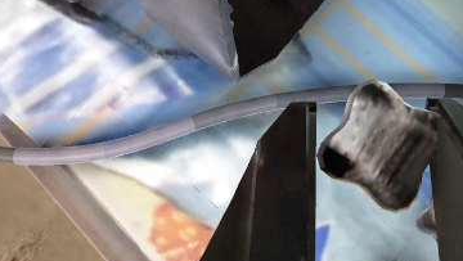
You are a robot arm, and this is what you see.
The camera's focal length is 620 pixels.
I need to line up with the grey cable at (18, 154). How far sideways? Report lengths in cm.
13.0 cm left to line up with the grey cable at (18, 154).
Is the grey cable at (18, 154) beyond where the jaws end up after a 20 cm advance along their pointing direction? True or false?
false
